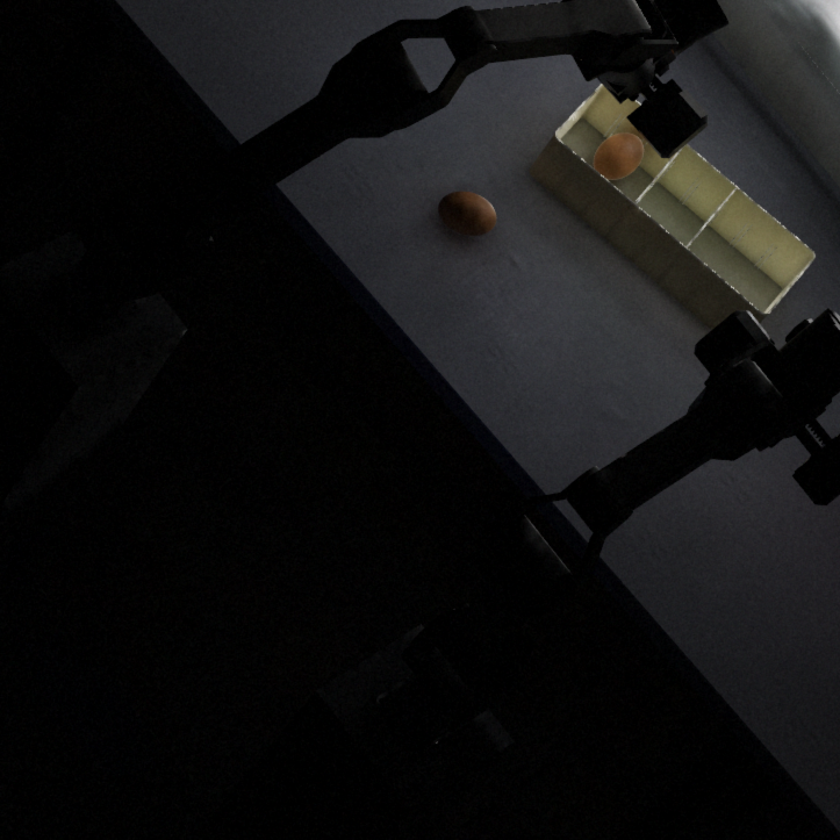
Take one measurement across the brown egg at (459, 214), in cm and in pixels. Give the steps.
Real span ~ 5.7 cm
Endpoints: (439, 214), (496, 214)
Span in the image = 496 - 439 = 57 px
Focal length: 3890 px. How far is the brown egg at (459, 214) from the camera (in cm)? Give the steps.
Depth = focal length * real span / span in the image = 3890 * 5.7 / 57 = 389.0 cm
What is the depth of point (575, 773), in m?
4.543
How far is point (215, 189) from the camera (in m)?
3.562
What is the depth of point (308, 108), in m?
3.553
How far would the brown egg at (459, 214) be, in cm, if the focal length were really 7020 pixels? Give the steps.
Depth = focal length * real span / span in the image = 7020 * 5.7 / 57 = 702.0 cm
